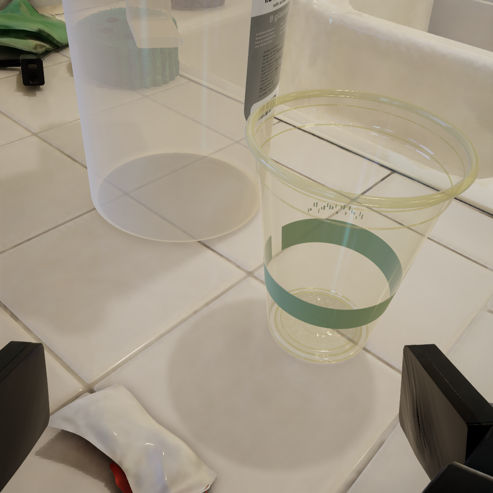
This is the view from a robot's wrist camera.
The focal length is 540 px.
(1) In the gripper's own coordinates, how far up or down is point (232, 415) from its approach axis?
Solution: Down 65 mm
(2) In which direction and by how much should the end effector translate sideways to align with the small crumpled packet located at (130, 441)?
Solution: Left 40 mm
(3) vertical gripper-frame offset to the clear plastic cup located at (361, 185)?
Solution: Up 31 mm
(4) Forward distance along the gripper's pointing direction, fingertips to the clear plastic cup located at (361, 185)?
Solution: 135 mm
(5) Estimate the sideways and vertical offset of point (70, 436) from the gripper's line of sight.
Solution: Left 68 mm and down 67 mm
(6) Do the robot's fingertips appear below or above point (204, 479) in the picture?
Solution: Above
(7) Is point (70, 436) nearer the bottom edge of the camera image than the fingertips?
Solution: Yes
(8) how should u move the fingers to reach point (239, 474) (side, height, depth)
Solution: Right 3 mm, down 78 mm and forward 60 mm
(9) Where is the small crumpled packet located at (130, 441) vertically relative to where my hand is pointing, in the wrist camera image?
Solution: Down 61 mm
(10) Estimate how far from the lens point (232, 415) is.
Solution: 239 mm
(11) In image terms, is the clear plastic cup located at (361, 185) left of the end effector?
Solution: No
